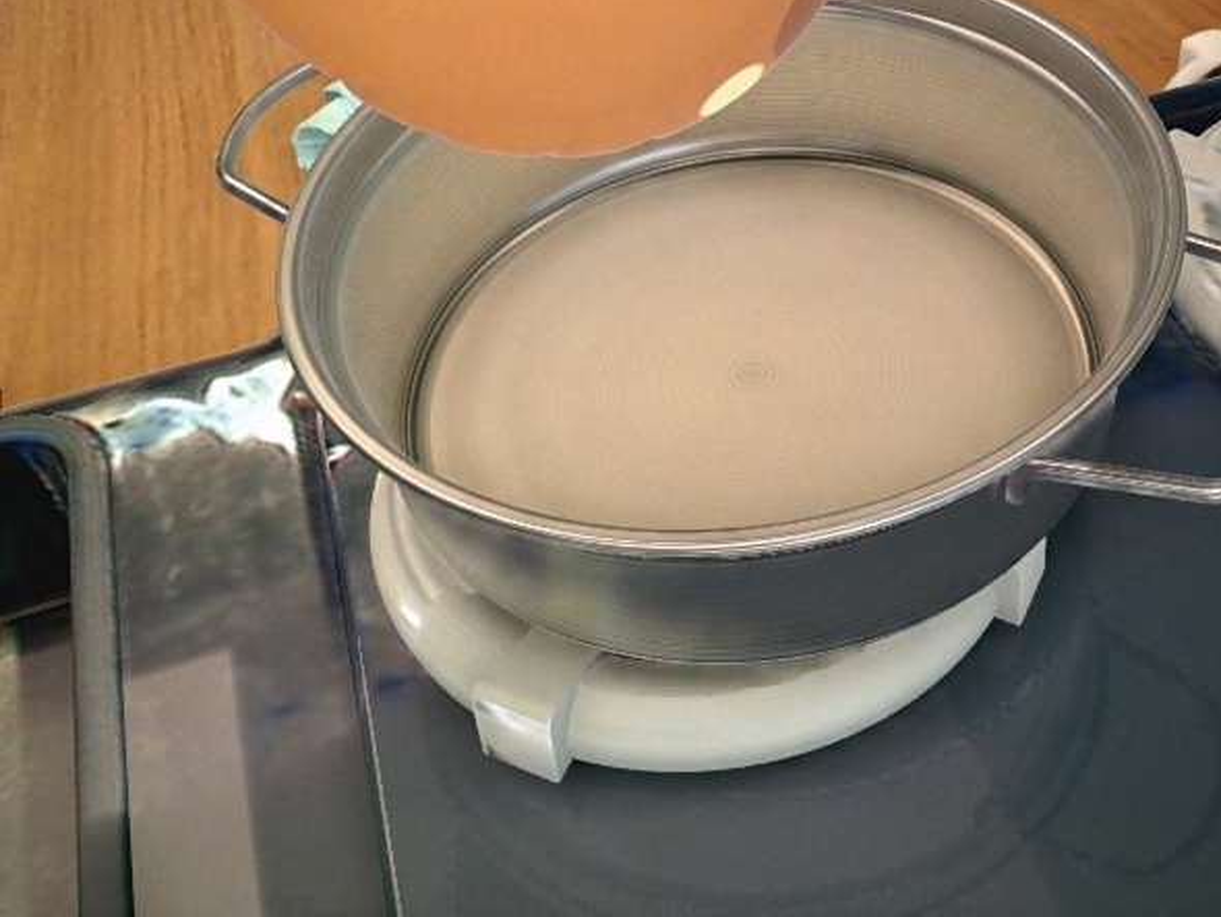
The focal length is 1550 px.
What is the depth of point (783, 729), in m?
0.162
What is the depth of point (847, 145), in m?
0.221
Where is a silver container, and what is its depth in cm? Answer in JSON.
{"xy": [928, 369], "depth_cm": 19.2}
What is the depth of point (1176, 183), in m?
0.168
